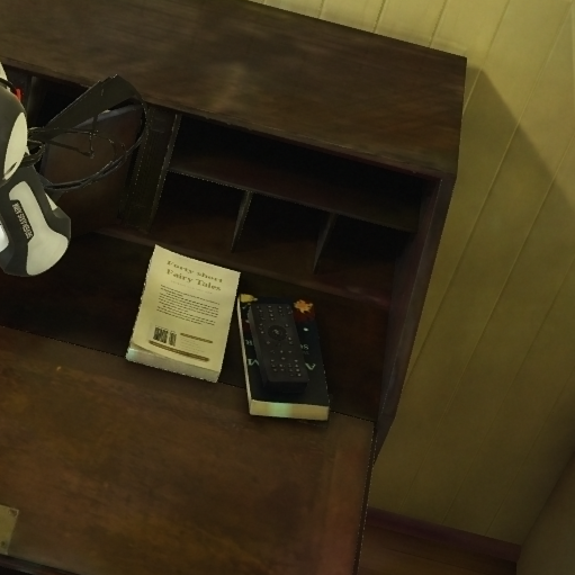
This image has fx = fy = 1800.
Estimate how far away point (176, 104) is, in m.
2.398
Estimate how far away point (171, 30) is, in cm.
250.4
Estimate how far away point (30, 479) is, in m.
2.274
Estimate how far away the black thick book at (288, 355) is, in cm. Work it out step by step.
Physical size ≈ 11.0 cm
Endpoints: (243, 361), (320, 352)
Apparent size = √((320 − 243)² + (361 − 352)²) = 78 px
Distance = focal length × physical size / apparent size = 1800 × 11.0 / 78 = 253.8 cm
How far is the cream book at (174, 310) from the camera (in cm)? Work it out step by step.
Physical size ≈ 12.6 cm
Endpoints: (140, 302), (229, 324)
Apparent size = √((229 − 140)² + (324 − 302)²) = 92 px
Distance = focal length × physical size / apparent size = 1800 × 12.6 / 92 = 246.5 cm
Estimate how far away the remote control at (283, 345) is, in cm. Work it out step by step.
Physical size ≈ 6.2 cm
Endpoints: (256, 352), (300, 342)
Apparent size = √((300 − 256)² + (352 − 342)²) = 45 px
Distance = focal length × physical size / apparent size = 1800 × 6.2 / 45 = 248.0 cm
